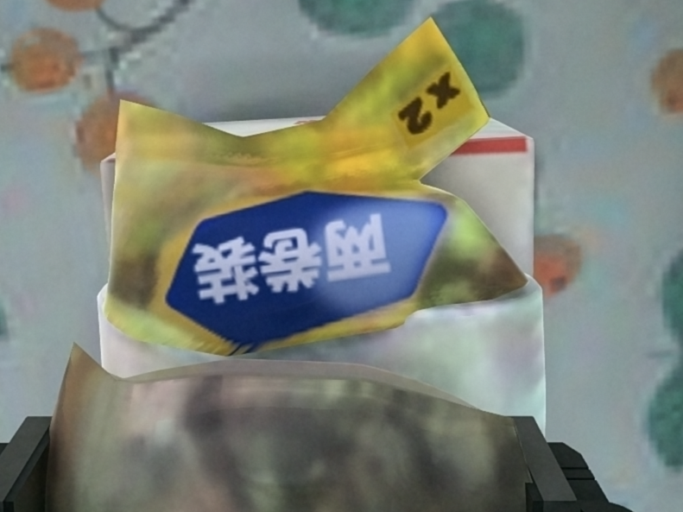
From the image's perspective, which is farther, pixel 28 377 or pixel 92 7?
pixel 28 377

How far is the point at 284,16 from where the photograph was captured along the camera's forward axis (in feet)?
1.044

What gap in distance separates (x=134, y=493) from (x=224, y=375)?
2.3 centimetres

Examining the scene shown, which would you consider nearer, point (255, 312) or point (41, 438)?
point (41, 438)

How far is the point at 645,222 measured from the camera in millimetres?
337

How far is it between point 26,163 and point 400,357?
163 mm

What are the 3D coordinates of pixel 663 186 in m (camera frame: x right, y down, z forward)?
(0.101, -0.022, 0.335)

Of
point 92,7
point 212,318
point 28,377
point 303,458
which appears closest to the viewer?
point 303,458

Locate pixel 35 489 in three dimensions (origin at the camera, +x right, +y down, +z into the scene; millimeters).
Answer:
(-49, 37, 168)

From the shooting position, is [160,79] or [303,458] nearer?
[303,458]

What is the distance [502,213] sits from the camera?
0.250 meters

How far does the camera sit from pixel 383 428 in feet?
0.535

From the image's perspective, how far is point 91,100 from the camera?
0.321 m

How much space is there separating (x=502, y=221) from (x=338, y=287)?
2.30 inches

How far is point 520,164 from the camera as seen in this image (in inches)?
9.76

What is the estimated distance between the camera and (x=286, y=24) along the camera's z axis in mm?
319

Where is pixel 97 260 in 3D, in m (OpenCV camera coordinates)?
(-0.077, 0.001, 0.333)

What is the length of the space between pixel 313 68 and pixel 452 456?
7.25 inches

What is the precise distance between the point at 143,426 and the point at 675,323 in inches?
8.98

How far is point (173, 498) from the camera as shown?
0.163m

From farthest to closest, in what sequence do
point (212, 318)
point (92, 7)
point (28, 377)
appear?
point (28, 377) > point (92, 7) > point (212, 318)

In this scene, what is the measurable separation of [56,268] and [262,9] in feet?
0.340

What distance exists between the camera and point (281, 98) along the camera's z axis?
324mm
